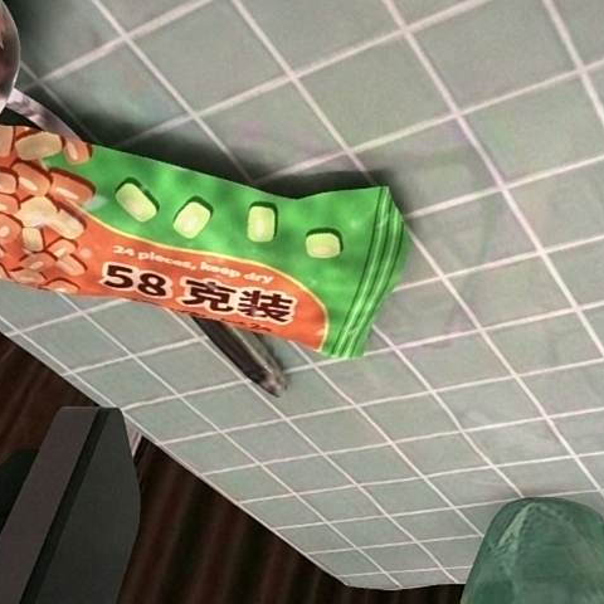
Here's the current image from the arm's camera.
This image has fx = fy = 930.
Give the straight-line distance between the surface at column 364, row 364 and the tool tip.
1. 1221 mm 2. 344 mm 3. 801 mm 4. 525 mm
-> 2. 344 mm
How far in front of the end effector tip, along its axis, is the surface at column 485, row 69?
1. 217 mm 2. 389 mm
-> 1. 217 mm
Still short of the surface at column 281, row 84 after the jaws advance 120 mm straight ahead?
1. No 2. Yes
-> 2. Yes
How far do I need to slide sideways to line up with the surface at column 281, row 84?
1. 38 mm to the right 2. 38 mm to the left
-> 2. 38 mm to the left
